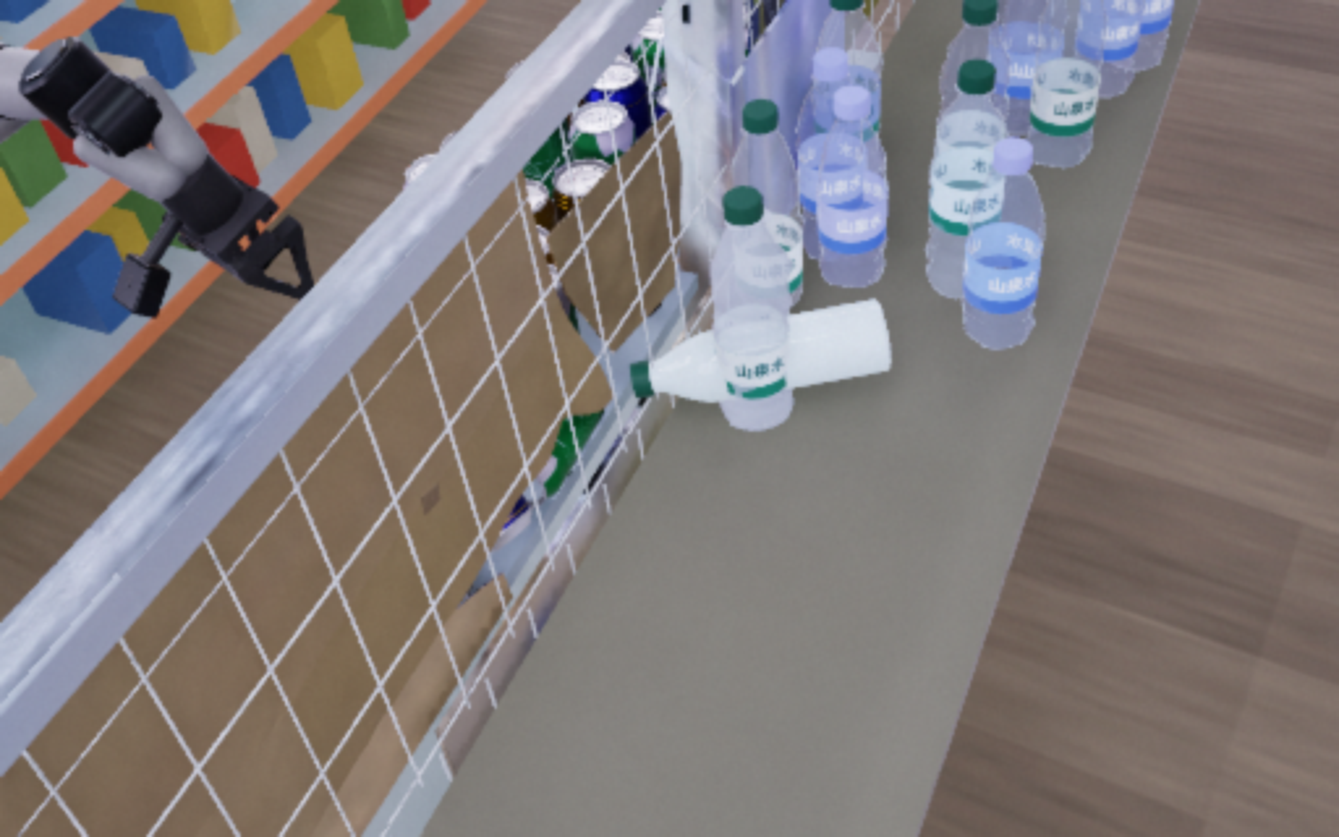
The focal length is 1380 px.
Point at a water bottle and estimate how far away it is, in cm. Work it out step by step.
Pixel: (744, 294)
Endpoints: (714, 308), (789, 308)
Size in the image = 789 − 714 = 75 px
Actual size ≈ 6.0 cm
Distance from the camera = focal length × actual size ÷ size in the image = 1380 × 6.0 ÷ 75 = 110.4 cm
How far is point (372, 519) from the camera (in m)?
0.91
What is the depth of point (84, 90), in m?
1.09
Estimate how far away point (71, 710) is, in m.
0.70
